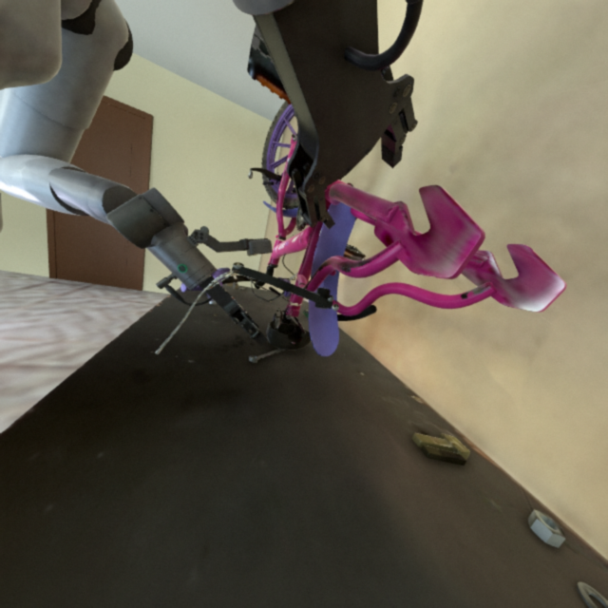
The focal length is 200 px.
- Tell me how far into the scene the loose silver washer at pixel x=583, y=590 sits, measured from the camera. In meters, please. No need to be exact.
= 0.17
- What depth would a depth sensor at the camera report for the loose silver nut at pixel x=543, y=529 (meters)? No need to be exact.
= 0.20
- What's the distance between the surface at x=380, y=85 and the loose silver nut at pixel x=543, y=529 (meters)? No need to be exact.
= 0.41
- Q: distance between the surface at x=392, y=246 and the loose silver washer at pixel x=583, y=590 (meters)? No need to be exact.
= 0.33
